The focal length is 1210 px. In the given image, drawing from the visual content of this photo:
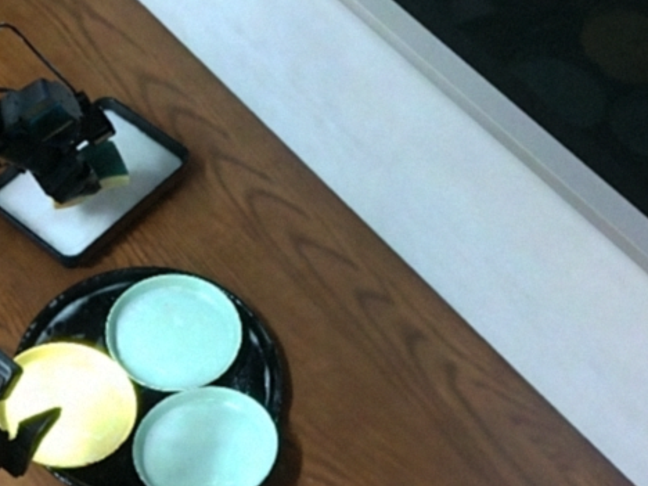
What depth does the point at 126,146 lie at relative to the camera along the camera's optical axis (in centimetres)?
184.2

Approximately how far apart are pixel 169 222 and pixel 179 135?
17.1 cm

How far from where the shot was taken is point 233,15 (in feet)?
6.03

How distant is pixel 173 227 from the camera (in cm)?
178.7

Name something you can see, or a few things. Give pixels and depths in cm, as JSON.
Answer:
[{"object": "pale green plate", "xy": [233, 435], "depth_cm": 158.1}]

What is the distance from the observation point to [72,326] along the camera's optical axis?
65.60 inches

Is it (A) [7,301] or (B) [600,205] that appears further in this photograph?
(A) [7,301]

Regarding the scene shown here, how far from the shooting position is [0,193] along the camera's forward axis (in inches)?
69.38

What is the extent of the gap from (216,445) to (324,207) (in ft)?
1.45

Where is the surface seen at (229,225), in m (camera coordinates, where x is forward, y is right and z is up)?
(1.803, -0.142, 0.027)

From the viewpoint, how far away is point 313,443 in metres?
1.61

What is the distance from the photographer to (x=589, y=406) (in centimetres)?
162.6

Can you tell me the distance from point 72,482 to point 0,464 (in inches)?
10.59

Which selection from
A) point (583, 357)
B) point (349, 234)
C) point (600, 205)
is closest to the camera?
point (600, 205)

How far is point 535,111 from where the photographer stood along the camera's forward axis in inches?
57.98

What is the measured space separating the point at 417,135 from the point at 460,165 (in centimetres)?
7.9

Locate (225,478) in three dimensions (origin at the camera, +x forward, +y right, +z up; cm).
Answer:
(153.5, -12.6, -29.8)
